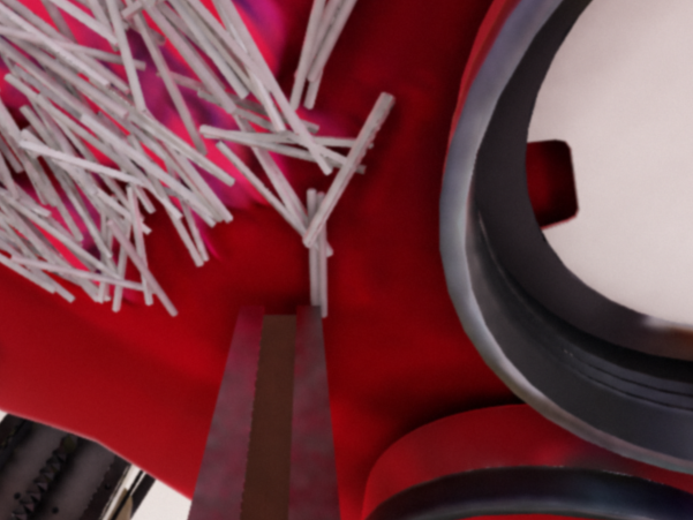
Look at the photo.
Guess how far pixel (490,127) is from the lens. (in cm) Just the number.
Answer: 6.9
How far does pixel (584,67) lie from the point of view of this shot (cm)? Just the number.
Answer: 6.4
What's the distance from my viewpoint to pixel (530,420) (cm)? Just the number.
Answer: 9.4
What is the distance between the camera and pixel (246,504) (cm)? Just the number.
Answer: 6.2
Measure the straight-line distance from pixel (490,127) to pixel (584,67). (in cm) Just the number.
Answer: 1.1
